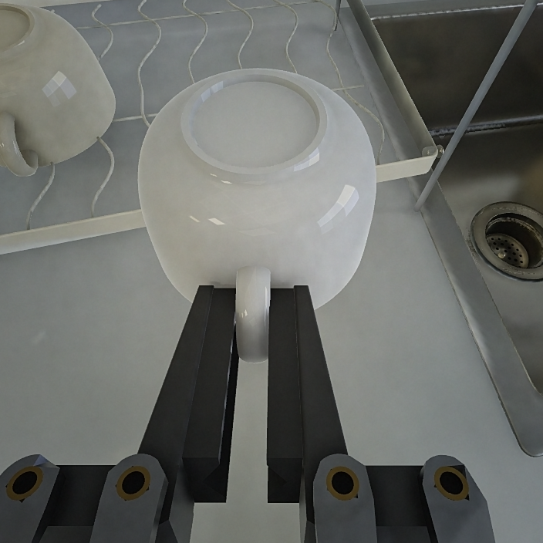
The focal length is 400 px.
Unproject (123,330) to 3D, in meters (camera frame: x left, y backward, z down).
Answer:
(0.094, -0.252, 0.037)

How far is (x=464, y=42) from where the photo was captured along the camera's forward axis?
0.444 meters

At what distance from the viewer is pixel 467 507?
0.070 meters

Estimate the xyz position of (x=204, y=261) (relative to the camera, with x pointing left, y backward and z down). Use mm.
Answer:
(20, -121, -3)

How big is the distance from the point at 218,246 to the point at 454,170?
20.19 inches

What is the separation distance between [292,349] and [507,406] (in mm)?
193

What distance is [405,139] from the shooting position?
32.6cm

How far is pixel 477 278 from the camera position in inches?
10.62

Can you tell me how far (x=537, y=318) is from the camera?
442mm

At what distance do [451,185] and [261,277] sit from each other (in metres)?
0.488

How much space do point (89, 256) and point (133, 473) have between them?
22.9cm

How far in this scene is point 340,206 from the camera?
0.384ft

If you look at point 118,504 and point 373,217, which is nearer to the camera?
point 118,504

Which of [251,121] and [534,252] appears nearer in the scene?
[251,121]

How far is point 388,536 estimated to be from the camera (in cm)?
7.5

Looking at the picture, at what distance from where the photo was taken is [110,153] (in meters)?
0.253
